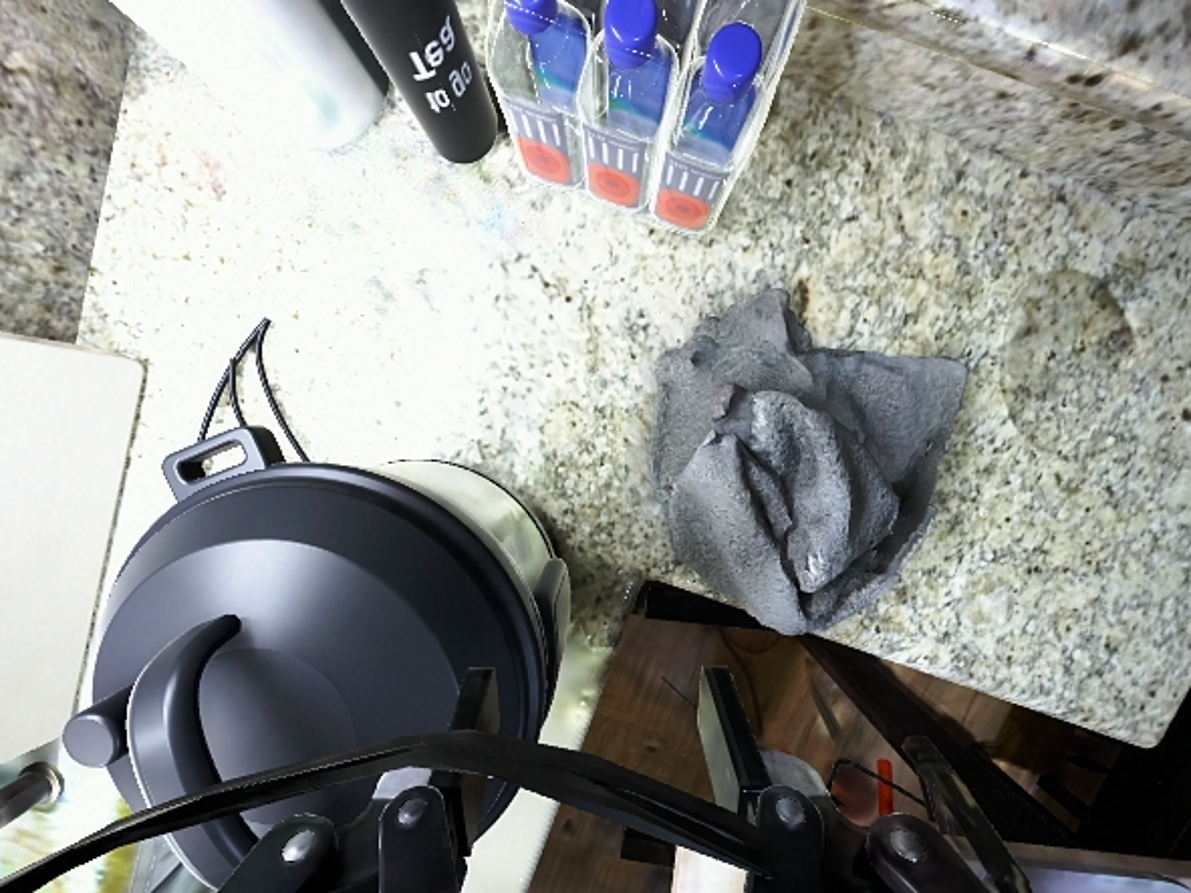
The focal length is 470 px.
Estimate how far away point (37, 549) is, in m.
0.443
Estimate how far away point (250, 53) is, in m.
0.334
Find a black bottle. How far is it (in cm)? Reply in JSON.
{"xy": [412, 31], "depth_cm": 29.6}
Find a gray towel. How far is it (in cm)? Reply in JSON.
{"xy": [821, 529], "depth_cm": 37.0}
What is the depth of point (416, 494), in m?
0.277
